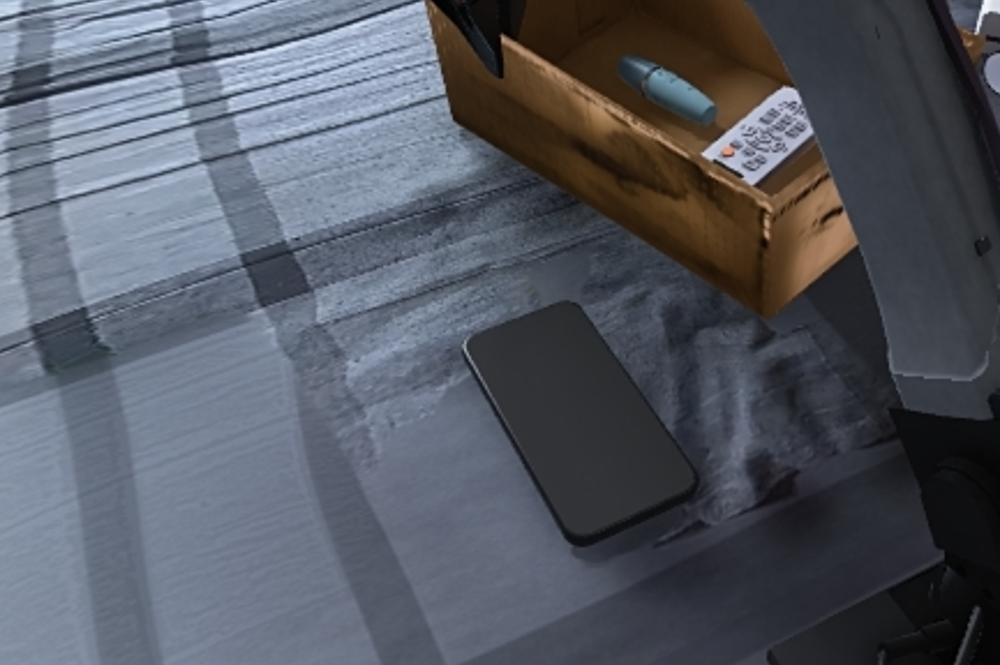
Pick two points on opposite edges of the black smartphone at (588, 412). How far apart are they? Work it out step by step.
True size ≈ 7.9 cm
Opposite edges: (517, 453), (636, 386)
Size in pixels = sqrt((636 - 517)^2 + (453 - 386)^2) = 137 px
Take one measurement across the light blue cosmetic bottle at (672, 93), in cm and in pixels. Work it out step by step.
True size ≈ 6.3 cm
Opposite edges: (644, 76), (715, 119)
Size in pixels = sqrt((715 - 644)^2 + (119 - 76)^2) = 83 px
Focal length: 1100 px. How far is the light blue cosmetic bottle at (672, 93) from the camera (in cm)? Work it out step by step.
Depth = focal length * true size / size in pixels = 1100 * 6.3 / 83 = 83.5 cm
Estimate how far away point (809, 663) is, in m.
0.48
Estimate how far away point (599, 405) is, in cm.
61.5
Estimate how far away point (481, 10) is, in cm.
67.1
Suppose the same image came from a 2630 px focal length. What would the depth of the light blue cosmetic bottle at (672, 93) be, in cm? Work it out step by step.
Depth = focal length * true size / size in pixels = 2630 * 6.3 / 83 = 199.6 cm
